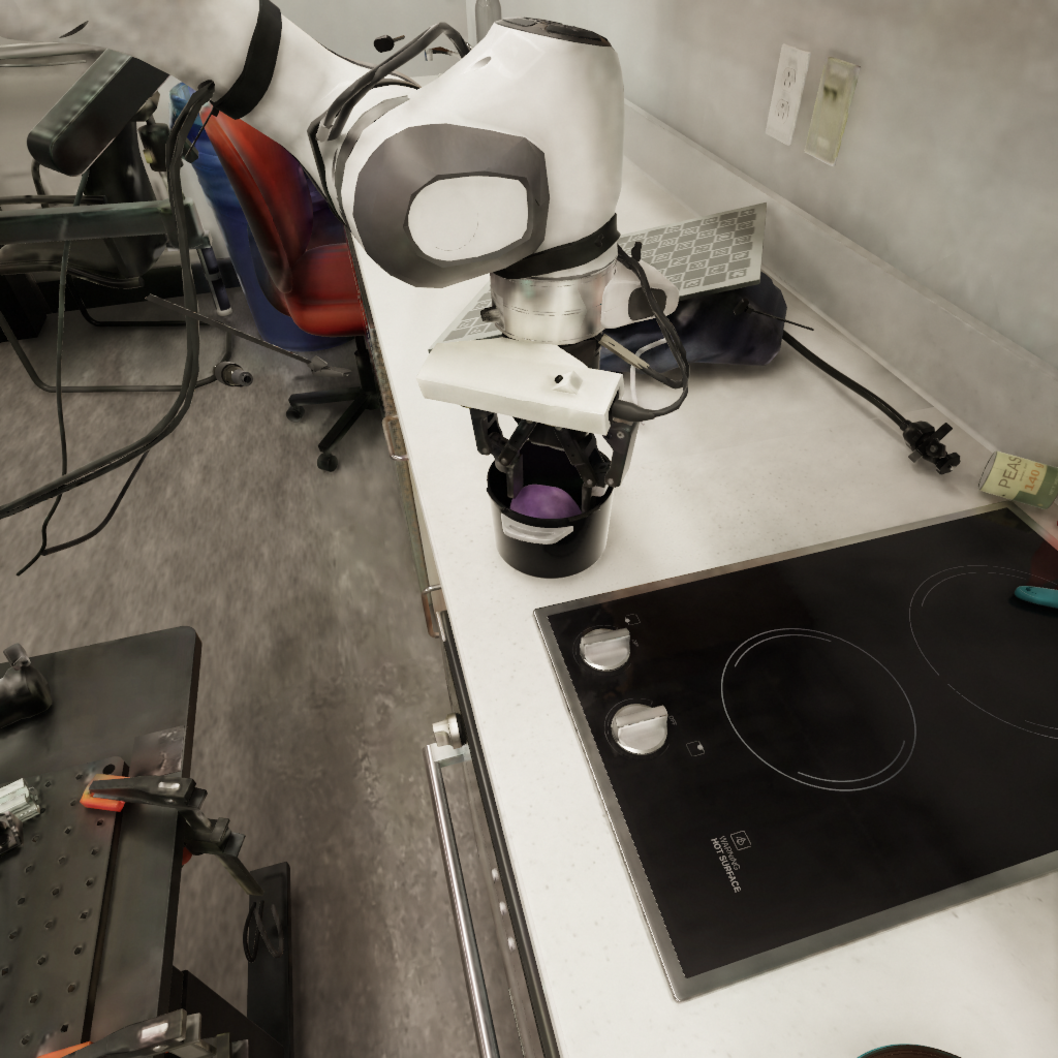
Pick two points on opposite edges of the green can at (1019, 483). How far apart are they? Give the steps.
Actual size: about 4.2 cm
Opposite edges: (1014, 500), (1027, 458)
Size in the image = sqrt((1027 - 1014)^2 + (500 - 458)^2) = 44 px
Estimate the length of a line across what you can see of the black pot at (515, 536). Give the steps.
Actual size: about 10.7 cm
Opposite edges: (490, 513), (606, 539)
Size in the image = sqrt((606 - 490)^2 + (539 - 513)^2) = 119 px
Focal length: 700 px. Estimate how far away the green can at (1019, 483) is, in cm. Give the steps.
Depth = focal length * actual size / size in the image = 700 * 4.2 / 44 = 66.8 cm
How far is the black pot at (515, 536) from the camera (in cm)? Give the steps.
Depth = focal length * actual size / size in the image = 700 * 10.7 / 119 = 62.9 cm
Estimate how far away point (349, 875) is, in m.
1.294
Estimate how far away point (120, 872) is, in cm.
58.3
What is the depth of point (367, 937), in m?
1.219
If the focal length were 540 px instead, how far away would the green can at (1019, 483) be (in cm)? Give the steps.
Depth = focal length * actual size / size in the image = 540 * 4.2 / 44 = 51.5 cm
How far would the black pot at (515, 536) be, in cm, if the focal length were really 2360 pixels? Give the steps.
Depth = focal length * actual size / size in the image = 2360 * 10.7 / 119 = 212.2 cm
